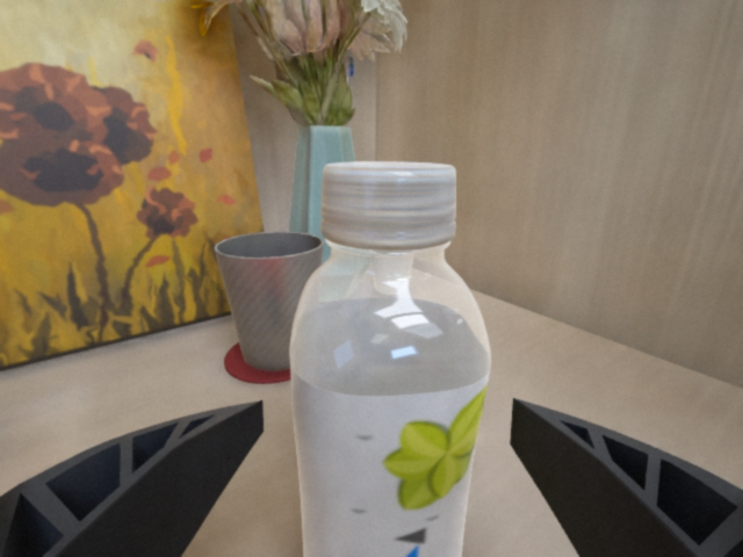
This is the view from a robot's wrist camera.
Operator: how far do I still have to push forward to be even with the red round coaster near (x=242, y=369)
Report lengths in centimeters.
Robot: 19.2 centimeters or so.
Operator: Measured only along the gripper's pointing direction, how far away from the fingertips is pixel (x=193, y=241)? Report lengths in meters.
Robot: 0.279 meters in the pointing direction.
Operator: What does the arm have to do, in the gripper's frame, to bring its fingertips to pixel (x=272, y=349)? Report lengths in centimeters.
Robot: In gripper coordinates, the offset from the fingertips to pixel (x=272, y=349) is 9.3 centimeters to the left, 4.1 centimeters down and 18.2 centimeters forward.
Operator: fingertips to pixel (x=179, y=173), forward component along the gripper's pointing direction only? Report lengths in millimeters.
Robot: Pixel (x=179, y=173) is 275 millimeters ahead.
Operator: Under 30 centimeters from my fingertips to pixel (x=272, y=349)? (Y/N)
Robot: Y
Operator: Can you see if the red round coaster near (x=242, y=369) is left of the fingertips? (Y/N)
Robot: Y
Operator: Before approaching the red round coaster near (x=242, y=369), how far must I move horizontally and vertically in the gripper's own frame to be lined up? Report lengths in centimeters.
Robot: Go 12.3 centimeters to the left and 6.2 centimeters down.
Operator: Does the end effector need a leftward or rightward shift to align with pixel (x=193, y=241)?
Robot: For pixel (x=193, y=241), it's left.
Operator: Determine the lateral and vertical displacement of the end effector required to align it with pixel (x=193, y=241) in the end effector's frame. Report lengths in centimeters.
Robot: Aligning the claw with pixel (x=193, y=241) in the gripper's frame takes 20.3 centimeters to the left and 4.3 centimeters up.
